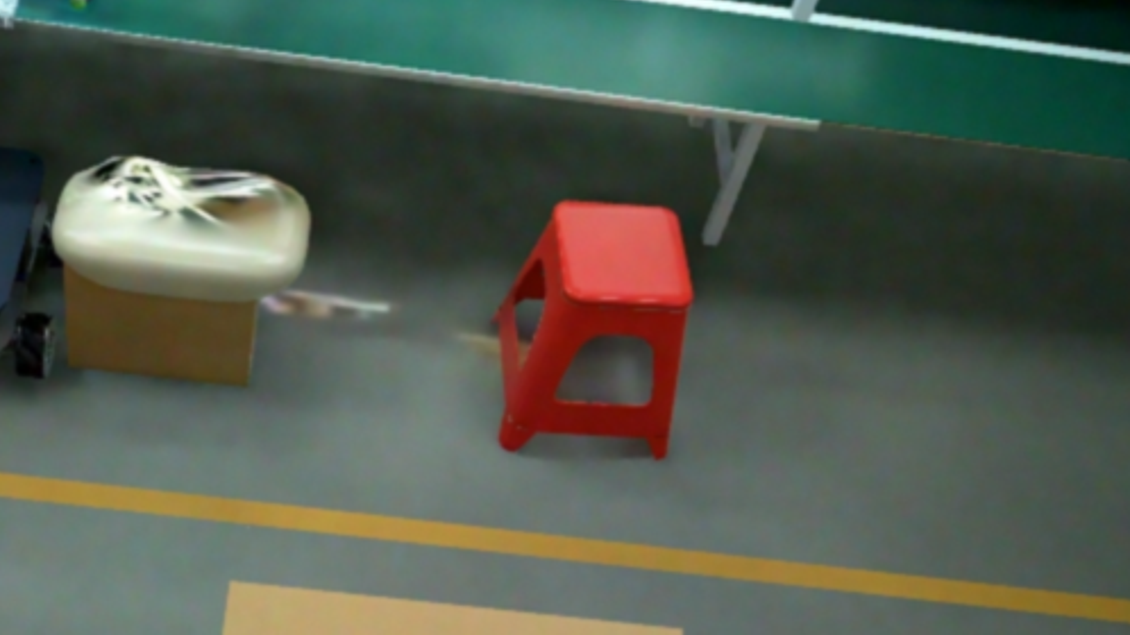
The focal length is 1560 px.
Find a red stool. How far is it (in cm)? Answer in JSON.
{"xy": [631, 261], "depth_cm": 325.0}
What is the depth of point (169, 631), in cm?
306.7
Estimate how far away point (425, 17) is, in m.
3.288
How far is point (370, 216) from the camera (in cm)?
389.7
